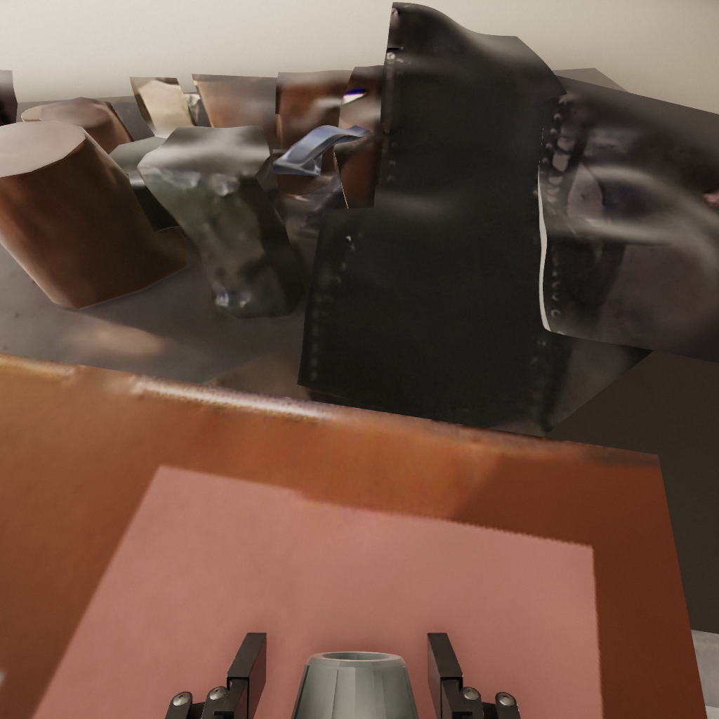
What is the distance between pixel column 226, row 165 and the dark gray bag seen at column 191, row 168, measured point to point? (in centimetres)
9.2cm
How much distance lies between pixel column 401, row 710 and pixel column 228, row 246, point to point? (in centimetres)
121.0cm
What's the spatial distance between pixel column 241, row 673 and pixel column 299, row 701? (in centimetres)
2.0cm
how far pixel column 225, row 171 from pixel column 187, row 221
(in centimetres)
21.7cm
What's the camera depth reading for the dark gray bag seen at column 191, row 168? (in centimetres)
94.0cm
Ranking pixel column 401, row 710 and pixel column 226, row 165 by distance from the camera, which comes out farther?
pixel column 226, row 165
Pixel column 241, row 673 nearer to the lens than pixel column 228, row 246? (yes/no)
yes
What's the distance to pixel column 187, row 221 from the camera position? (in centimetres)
105.4cm
